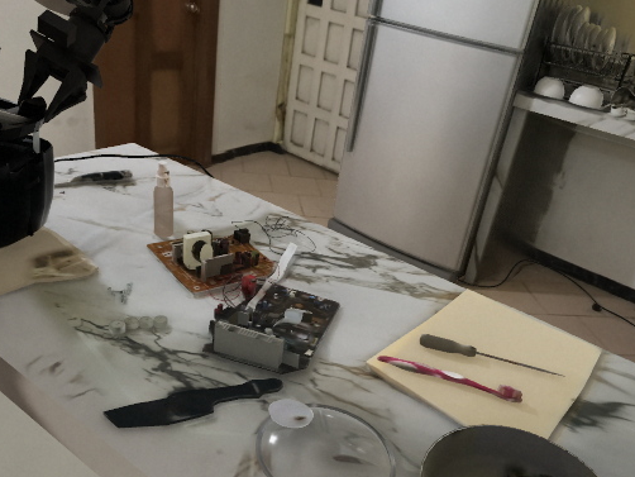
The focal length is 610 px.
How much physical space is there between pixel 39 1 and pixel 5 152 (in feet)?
0.893

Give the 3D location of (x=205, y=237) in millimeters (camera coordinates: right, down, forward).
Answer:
(-170, 0, 928)

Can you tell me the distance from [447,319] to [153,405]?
1.469ft

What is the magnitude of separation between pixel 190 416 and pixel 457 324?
425 mm

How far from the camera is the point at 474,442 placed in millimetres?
645

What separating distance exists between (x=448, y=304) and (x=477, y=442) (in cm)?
31.7

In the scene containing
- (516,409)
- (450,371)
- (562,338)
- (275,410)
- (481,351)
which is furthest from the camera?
(562,338)

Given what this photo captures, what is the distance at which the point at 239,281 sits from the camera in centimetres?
91.7

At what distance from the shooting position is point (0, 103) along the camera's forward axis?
938mm

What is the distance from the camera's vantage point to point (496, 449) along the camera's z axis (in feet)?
2.137

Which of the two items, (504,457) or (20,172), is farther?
(20,172)

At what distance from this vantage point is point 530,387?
2.549 feet

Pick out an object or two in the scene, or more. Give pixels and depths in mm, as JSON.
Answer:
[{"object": "screwdriver", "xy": [434, 342], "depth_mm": 815}, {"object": "dark circuit board", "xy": [280, 327], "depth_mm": 821}, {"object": "glass pot lid", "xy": [326, 454], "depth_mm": 608}, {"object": "brown circuit board", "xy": [195, 254], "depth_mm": 918}]

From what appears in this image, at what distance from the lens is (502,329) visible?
2.938 feet

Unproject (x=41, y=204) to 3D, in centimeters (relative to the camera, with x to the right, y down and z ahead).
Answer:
(-41.1, -4.9, 91.5)

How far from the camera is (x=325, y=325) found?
841 mm

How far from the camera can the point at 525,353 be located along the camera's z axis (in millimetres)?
847

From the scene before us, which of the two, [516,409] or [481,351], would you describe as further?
[481,351]
